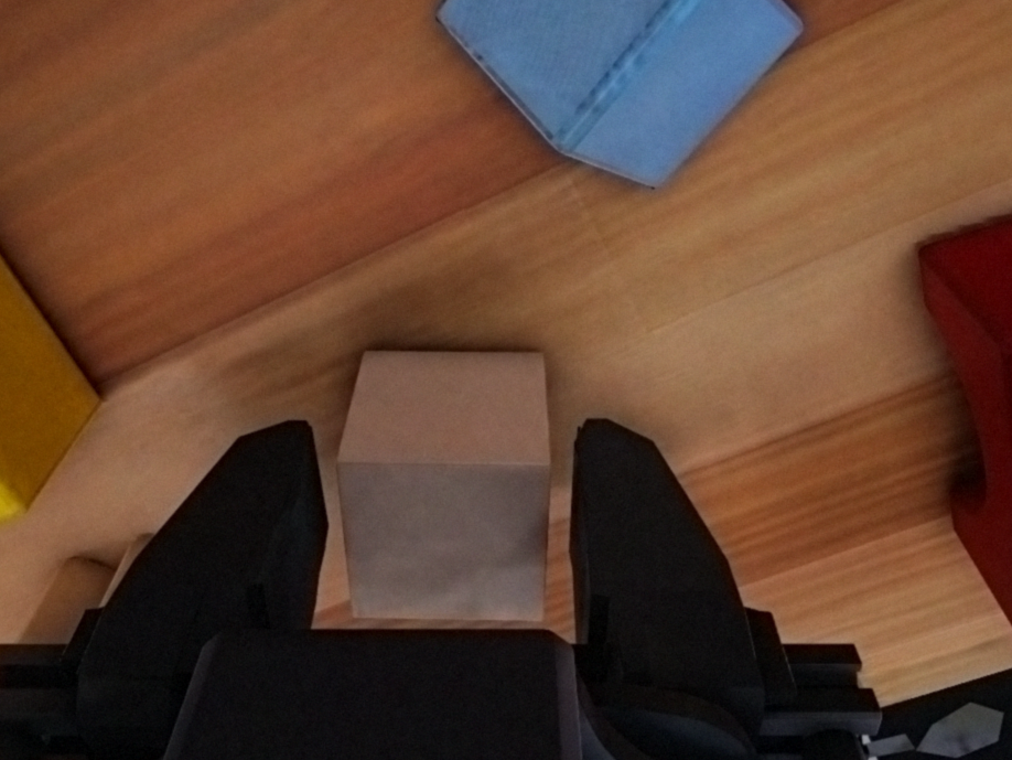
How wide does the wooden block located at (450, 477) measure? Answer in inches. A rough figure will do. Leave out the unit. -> 1
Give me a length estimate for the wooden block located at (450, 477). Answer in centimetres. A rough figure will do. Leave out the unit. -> 4
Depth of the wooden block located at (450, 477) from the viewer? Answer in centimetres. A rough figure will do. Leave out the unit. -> 12
